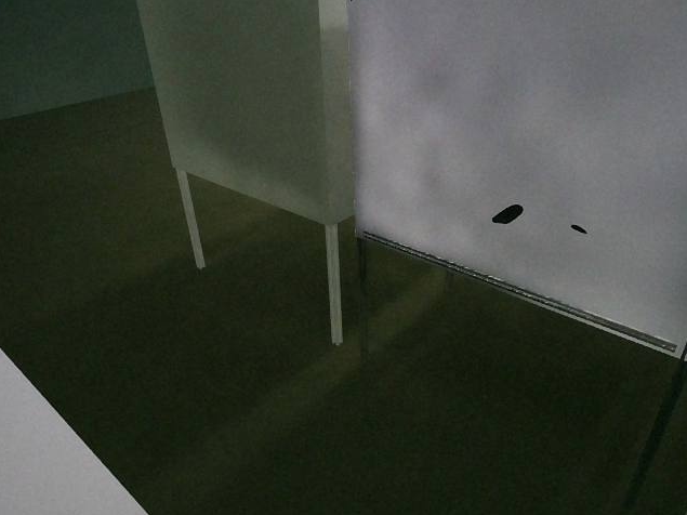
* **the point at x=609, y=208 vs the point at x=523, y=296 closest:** The point at x=609, y=208
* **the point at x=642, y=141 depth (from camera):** 1.3 m
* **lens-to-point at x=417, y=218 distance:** 1.9 m
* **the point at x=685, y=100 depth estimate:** 1.2 m
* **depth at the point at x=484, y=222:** 1.7 m
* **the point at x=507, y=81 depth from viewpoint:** 1.5 m
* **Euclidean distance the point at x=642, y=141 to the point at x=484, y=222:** 0.5 m
